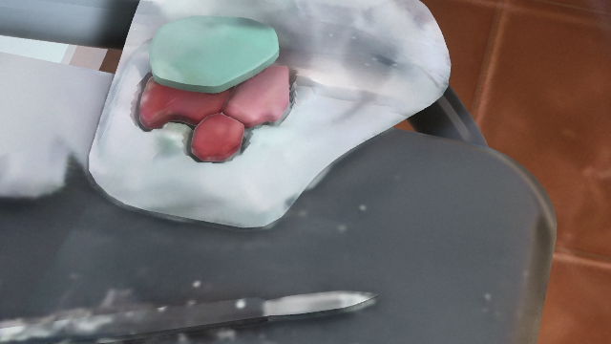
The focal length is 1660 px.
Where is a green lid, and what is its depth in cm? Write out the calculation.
Location: (191, 56)
Endpoints: (148, 51), (276, 57)
Apparent span = sqrt((276 - 148)^2 + (57 - 51)^2) = 128 px
Real span: about 5.9 cm
Distance = focal length * real span / apparent span = 1660 * 5.9 / 128 = 76.5 cm
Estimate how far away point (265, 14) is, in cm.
77.8
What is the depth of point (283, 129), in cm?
75.5
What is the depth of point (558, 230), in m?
1.877
